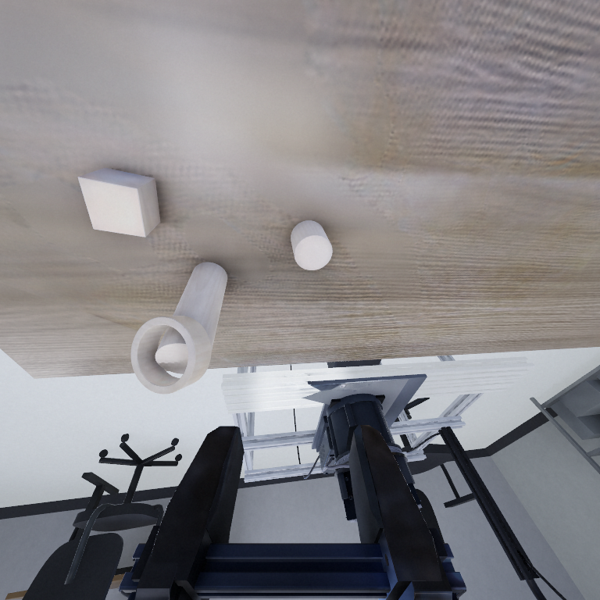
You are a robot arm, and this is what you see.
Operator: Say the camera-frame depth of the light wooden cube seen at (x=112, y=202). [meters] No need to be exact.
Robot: 0.13
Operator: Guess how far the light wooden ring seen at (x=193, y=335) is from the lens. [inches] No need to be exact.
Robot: 5
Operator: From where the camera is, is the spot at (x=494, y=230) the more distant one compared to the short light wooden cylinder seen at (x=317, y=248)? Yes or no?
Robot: yes
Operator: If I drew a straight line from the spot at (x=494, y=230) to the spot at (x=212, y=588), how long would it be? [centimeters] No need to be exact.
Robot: 29
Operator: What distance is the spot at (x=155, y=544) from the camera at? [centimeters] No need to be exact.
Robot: 7
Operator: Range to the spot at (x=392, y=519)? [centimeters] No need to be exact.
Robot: 7
